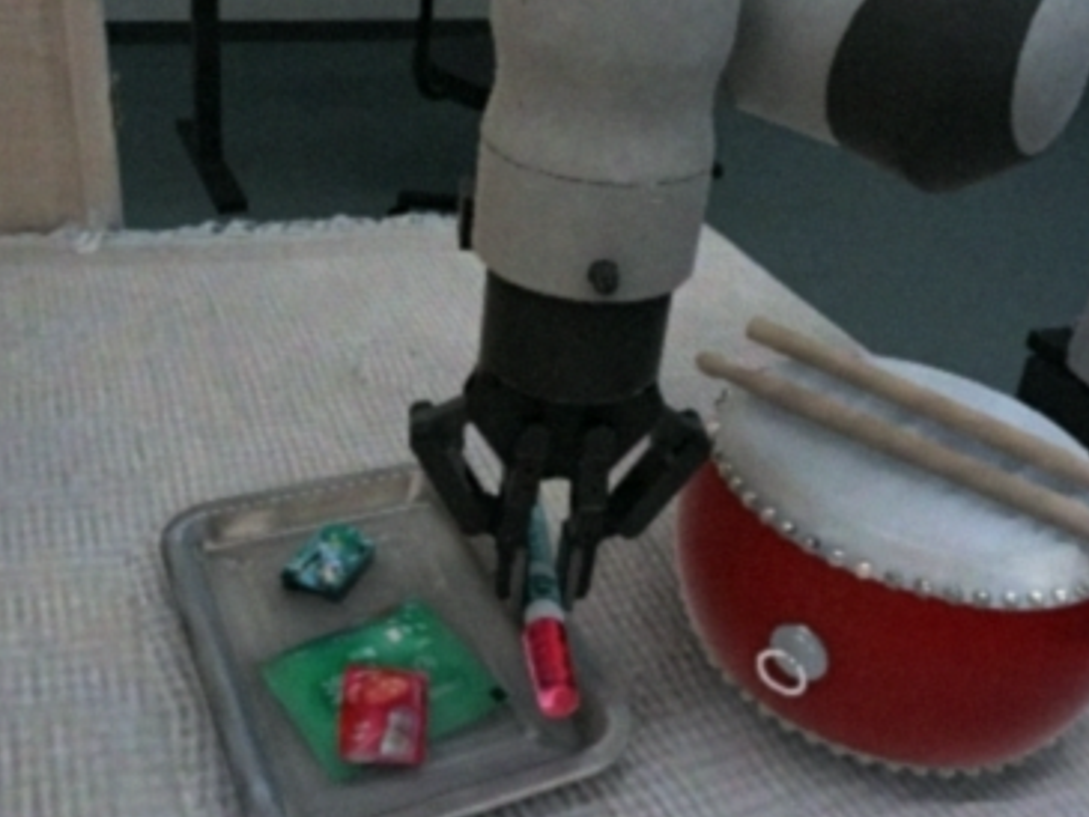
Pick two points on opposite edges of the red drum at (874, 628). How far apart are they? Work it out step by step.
Physical size ≈ 13.9 cm
Edges: (825, 742), (940, 480)
Size in the image = √((940 - 825)² + (742 - 480)²) = 286 px
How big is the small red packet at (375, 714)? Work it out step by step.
Physical size ≈ 4.1 cm
Edges: (340, 712), (426, 718)
Size in the image = √((426 - 340)² + (718 - 712)²) = 86 px
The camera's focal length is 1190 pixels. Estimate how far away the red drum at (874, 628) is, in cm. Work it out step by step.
Distance = focal length · physical size / size in the image = 1190 · 13.9 / 286 = 57.8 cm
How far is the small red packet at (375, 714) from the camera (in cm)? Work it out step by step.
Distance = focal length · physical size / size in the image = 1190 · 4.1 / 86 = 56.7 cm
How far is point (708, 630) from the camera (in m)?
0.612
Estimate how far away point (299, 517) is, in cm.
71.3
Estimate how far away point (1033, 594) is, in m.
0.531
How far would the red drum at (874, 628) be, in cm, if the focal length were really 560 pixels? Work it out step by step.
Distance = focal length · physical size / size in the image = 560 · 13.9 / 286 = 27.2 cm
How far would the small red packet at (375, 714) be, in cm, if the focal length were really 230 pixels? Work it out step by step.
Distance = focal length · physical size / size in the image = 230 · 4.1 / 86 = 11.0 cm
